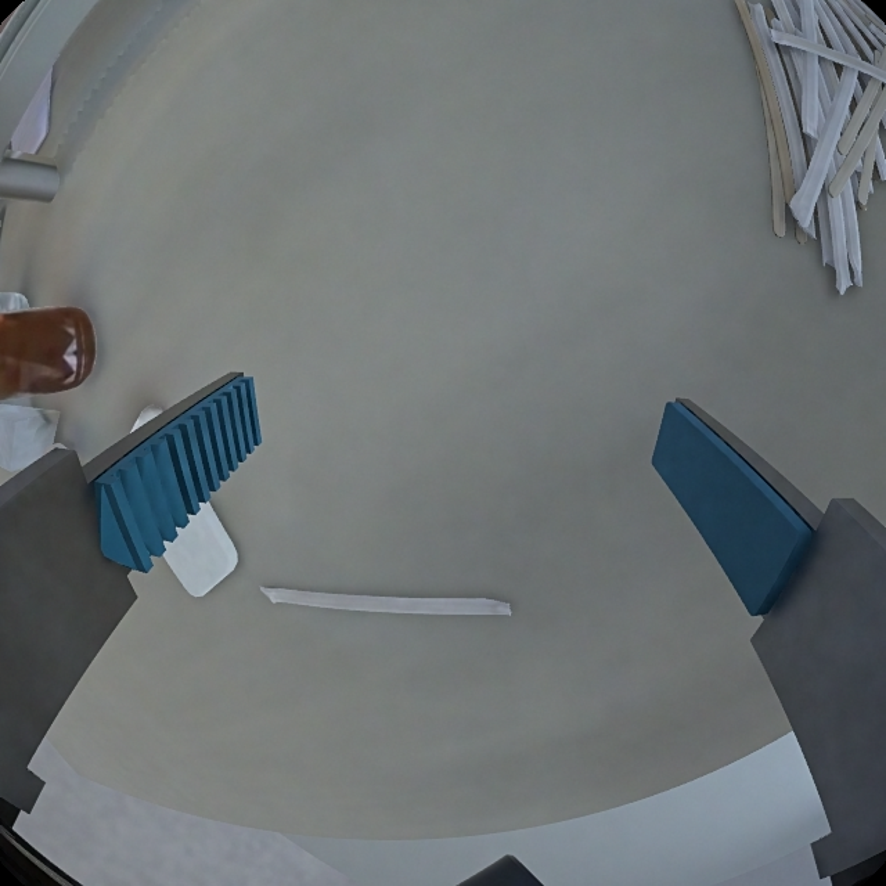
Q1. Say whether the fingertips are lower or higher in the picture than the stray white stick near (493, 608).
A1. higher

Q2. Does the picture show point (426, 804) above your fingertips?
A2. no

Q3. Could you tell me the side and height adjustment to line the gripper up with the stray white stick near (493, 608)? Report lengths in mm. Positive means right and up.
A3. 19, -128

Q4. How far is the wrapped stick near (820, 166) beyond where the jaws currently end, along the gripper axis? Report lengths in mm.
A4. 80

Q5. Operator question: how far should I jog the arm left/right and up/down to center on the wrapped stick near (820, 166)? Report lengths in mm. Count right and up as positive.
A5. 166, 102

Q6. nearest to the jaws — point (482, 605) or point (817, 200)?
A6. point (482, 605)

